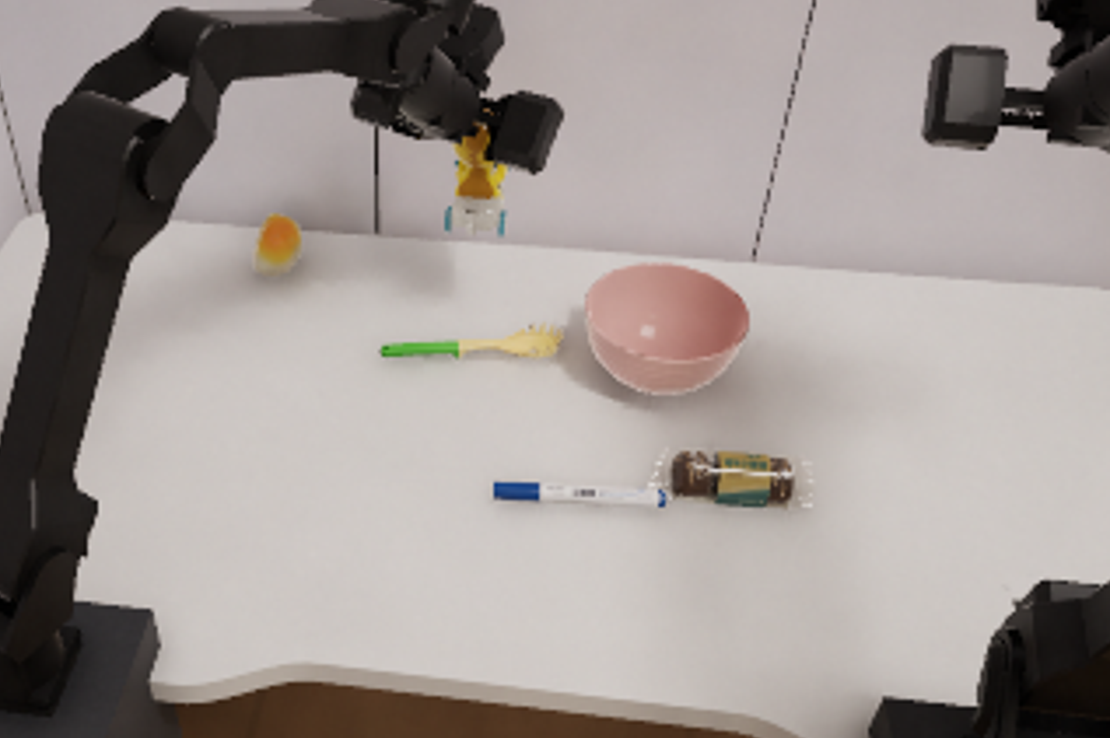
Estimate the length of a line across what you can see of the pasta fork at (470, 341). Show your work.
Real span ≈ 17.3 cm
Edges: (385, 345), (563, 338)
Span in pixels = √((563 − 385)² + (345 − 338)²) = 178 px
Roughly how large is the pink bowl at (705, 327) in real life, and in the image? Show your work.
Real span ≈ 15.1 cm
Edges: (589, 328), (749, 328)
Span in pixels = 749 − 589 = 160 px
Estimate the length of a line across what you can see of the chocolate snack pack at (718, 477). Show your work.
Real span ≈ 13.5 cm
Edges: (651, 473), (815, 484)
Span in pixels = √((815 − 651)² + (484 − 473)²) = 164 px
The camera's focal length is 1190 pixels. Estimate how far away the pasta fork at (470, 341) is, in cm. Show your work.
Depth = focal length × real span ÷ span in pixels = 1190 × 17.3 ÷ 178 = 115.7 cm
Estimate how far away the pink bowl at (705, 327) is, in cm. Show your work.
Depth = focal length × real span ÷ span in pixels = 1190 × 15.1 ÷ 160 = 112.3 cm
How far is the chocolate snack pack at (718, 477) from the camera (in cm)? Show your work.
Depth = focal length × real span ÷ span in pixels = 1190 × 13.5 ÷ 164 = 98.0 cm
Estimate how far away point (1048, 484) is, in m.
1.02
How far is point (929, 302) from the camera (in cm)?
121.2
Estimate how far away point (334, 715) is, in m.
1.72
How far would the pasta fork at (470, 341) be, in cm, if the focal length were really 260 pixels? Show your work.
Depth = focal length × real span ÷ span in pixels = 260 × 17.3 ÷ 178 = 25.3 cm
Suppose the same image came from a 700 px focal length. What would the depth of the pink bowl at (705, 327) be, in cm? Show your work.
Depth = focal length × real span ÷ span in pixels = 700 × 15.1 ÷ 160 = 66.1 cm
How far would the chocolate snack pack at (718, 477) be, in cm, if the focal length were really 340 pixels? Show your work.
Depth = focal length × real span ÷ span in pixels = 340 × 13.5 ÷ 164 = 28.0 cm
